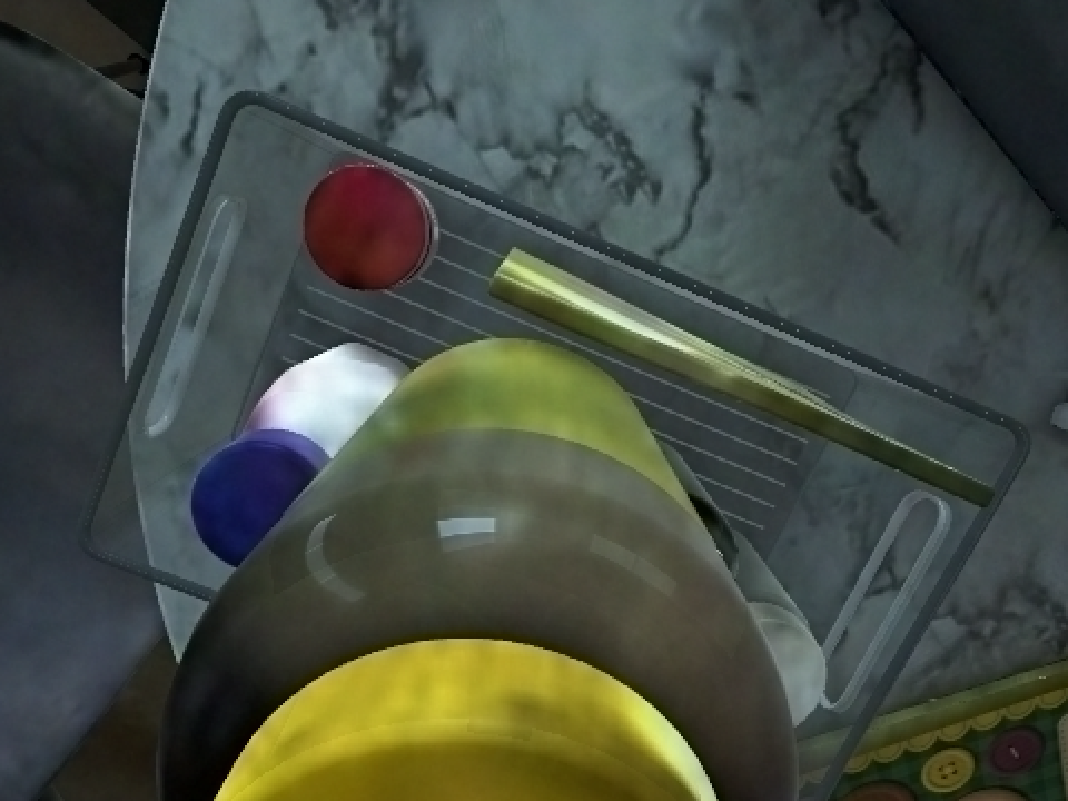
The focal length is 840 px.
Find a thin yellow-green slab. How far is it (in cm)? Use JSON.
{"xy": [813, 417], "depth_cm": 21.3}
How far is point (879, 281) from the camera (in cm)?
36.4
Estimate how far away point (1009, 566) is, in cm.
39.3
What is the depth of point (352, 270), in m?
0.306
